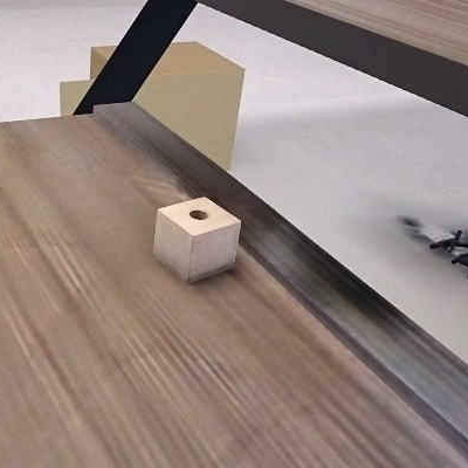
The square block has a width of 4.1 cm.
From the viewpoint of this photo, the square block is 32.3 cm away.
